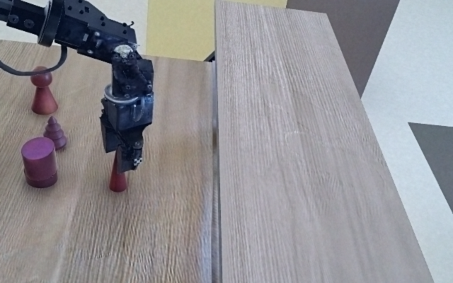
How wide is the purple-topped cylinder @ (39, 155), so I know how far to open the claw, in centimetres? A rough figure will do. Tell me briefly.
I'd say 4 centimetres.
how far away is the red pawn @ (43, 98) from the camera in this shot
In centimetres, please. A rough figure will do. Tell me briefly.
I'd estimate 74 centimetres.
